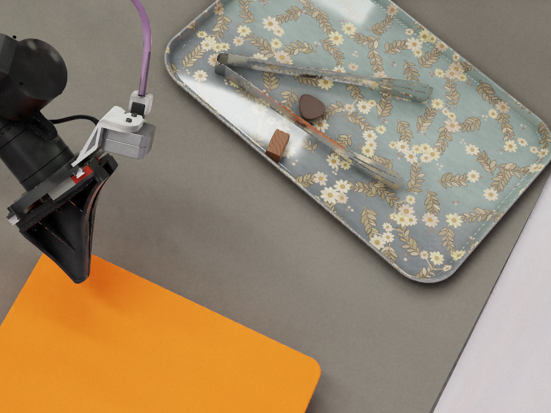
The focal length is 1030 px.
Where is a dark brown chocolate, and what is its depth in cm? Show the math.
Position in the image: (308, 102)
Opposite edges: (299, 100), (320, 116)
Size in the image = √((320 - 299)² + (116 - 100)²) = 26 px
Physical size ≈ 3.3 cm
Depth = focal length × physical size / size in the image = 1030 × 3.3 / 26 = 130.7 cm
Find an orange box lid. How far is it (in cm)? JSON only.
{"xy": [171, 366], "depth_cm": 106.6}
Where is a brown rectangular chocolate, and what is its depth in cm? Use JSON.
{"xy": [279, 142], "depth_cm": 123.6}
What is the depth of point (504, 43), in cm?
136.5
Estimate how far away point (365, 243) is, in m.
1.20
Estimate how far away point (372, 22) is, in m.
1.34
